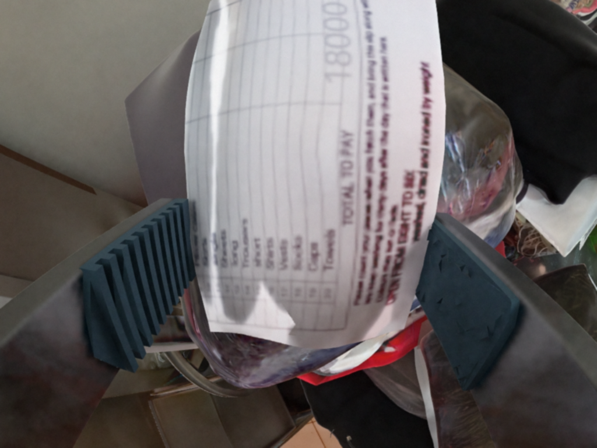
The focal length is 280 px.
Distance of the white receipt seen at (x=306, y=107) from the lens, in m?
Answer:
0.06 metres
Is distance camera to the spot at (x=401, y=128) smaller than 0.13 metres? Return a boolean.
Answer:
true
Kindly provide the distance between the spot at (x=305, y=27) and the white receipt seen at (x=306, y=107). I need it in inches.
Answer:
1 inch
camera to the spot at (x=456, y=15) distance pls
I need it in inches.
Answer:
8 inches
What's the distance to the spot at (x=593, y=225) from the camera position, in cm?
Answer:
22 centimetres
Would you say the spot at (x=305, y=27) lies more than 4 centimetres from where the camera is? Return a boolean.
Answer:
true
